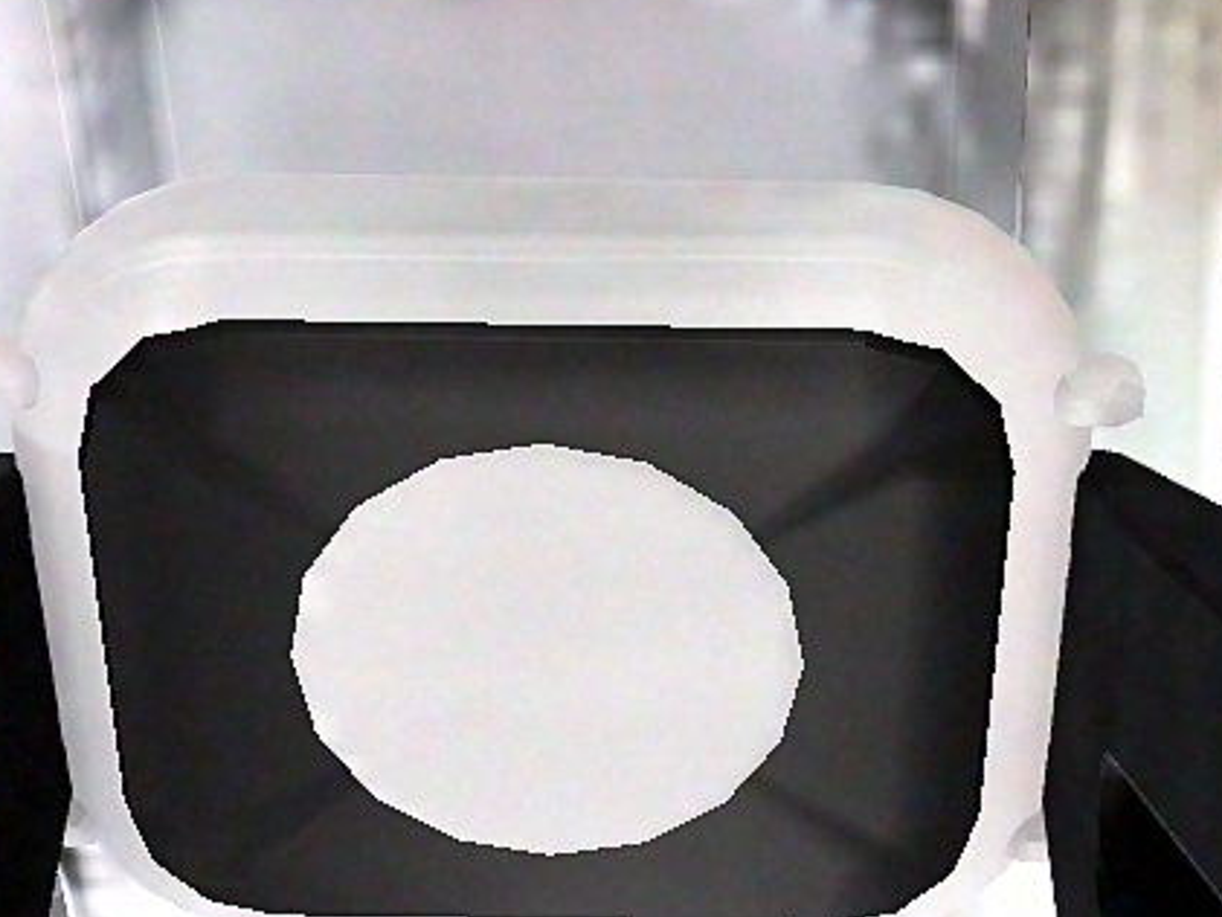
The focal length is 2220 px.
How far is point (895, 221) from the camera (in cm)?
8.7
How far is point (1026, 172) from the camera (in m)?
0.118
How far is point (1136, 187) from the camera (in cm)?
11.8
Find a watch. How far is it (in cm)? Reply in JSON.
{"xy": [489, 558], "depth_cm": 9.0}
